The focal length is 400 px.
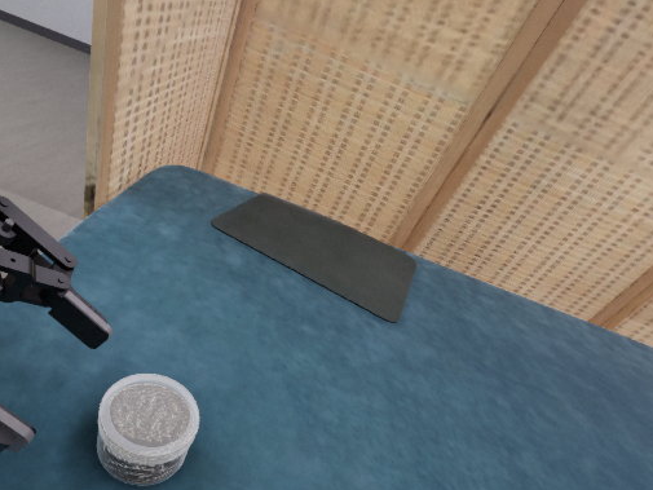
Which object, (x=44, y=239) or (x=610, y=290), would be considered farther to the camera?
(x=610, y=290)

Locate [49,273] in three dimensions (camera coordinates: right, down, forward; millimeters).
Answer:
(-168, 15, 208)

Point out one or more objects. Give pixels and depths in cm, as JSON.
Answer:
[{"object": "dark grey mat", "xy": [349, 257], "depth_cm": 57.8}, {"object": "cylindrical container", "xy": [144, 473], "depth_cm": 18.5}]

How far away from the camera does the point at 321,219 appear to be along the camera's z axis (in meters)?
0.654

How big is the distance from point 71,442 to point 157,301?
0.159 meters

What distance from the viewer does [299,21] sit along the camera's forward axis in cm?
85.2

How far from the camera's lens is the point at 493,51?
0.844m

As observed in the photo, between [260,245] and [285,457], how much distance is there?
292mm

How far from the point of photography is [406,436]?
0.334m

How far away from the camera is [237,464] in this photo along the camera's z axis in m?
0.236

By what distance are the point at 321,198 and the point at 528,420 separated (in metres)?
0.628

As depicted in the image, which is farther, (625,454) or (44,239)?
(625,454)

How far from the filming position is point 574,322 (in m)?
0.714

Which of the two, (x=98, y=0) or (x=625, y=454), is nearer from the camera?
(x=98, y=0)

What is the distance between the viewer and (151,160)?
2.094 ft

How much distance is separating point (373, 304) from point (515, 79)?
21.12 inches

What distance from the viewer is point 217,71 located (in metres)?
0.845

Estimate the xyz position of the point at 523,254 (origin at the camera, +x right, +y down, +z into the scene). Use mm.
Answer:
(380, 45, 991)
